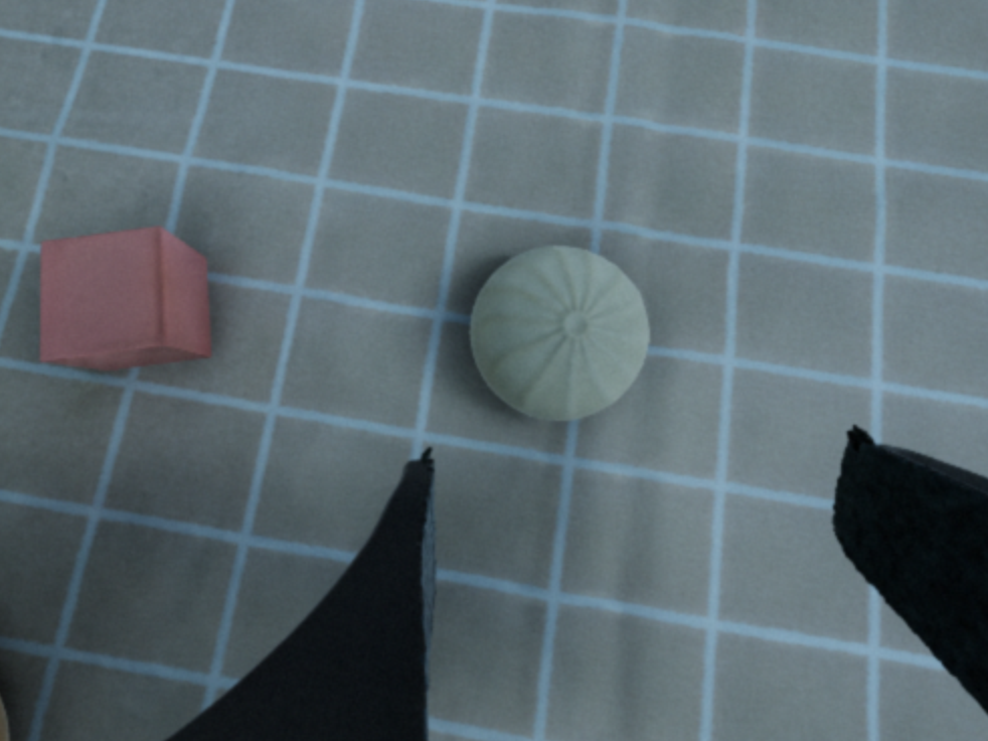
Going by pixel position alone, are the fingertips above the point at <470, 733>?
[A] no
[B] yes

[B]

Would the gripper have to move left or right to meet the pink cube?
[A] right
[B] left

[B]

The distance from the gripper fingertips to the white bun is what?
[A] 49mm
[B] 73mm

[A]

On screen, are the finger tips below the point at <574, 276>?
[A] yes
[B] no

[A]

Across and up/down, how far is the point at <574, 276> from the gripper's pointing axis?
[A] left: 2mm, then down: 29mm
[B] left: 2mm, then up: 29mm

[B]

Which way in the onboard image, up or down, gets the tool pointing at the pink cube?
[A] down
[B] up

[B]

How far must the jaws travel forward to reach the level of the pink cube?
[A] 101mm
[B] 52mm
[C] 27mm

[B]

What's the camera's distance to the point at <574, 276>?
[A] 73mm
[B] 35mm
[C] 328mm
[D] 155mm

[D]

